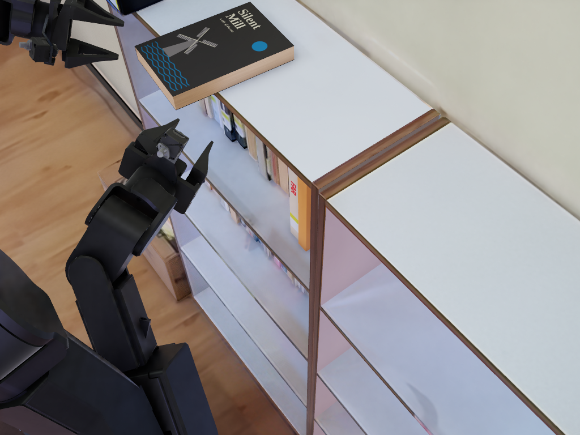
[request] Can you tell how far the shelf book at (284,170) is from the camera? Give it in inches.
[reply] approximately 44.7in
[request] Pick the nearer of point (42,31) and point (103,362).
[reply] point (103,362)
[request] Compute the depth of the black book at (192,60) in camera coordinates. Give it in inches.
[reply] approximately 36.7in
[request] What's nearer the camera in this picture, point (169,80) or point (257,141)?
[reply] point (169,80)
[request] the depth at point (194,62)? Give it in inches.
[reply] approximately 36.6in
